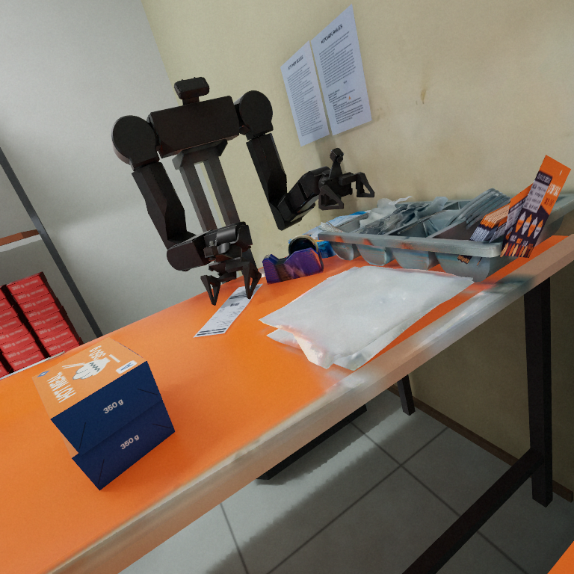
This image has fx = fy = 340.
Find the distance between the food box at (102, 397) and the camera. I need it in m. Tell me briefly.

Roughly 0.401m.

Give me the range from the camera to the spot at pixel (228, 256). I need it in m. Tell me briefly.

Estimated at 0.835m.

If I'm looking through this camera, how far away is the tape roll at (295, 243) in m? Tell me briefly.

Around 0.909m.

Is the spot at pixel (534, 405) less than 0.6m out from the lens? Return a boolean.

False

How much farther from the viewer is the spot at pixel (220, 187) than the spot at pixel (74, 412) in m? Tell me briefly.

0.847m.

Which is nearer in depth, the spot at pixel (73, 374) or the white paper receipt at (220, 323)? Tell me briefly.

Closer: the spot at pixel (73, 374)

Is the spot at pixel (184, 142) in front of the spot at pixel (449, 535), as seen from the camera? Return a boolean.

False

